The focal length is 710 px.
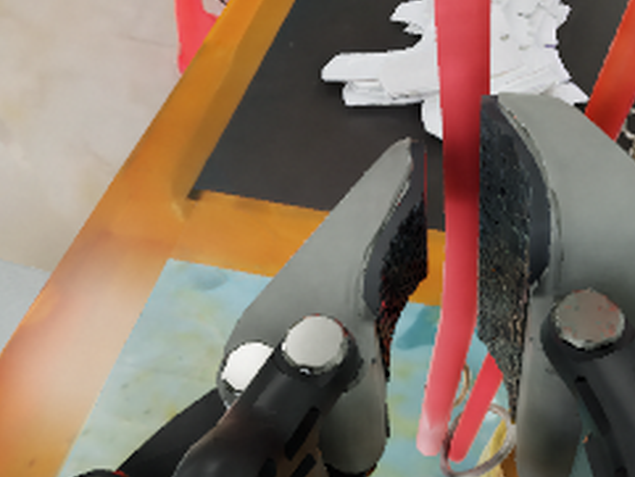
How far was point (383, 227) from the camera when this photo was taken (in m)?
0.10

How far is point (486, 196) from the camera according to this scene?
4.06 inches

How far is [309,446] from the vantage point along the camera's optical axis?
3.23 inches

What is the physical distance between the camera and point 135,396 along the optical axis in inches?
13.62

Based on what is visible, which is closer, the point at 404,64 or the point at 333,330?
the point at 333,330

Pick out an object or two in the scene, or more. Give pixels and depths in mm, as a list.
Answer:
- red glue brush (620,67): 100 mm

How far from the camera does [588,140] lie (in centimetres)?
8.5

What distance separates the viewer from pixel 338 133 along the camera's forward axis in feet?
1.48

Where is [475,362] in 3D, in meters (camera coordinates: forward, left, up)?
(0.346, -0.079, -0.062)

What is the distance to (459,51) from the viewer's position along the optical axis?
4.07 inches

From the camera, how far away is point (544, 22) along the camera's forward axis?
50.5cm

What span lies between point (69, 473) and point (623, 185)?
0.30 meters

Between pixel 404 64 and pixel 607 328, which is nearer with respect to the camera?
pixel 607 328

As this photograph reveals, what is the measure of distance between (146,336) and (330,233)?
27.8 cm

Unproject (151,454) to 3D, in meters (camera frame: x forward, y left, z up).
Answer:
(0.094, 0.021, -0.027)

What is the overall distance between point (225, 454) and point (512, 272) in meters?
0.05

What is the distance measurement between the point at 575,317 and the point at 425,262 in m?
0.05
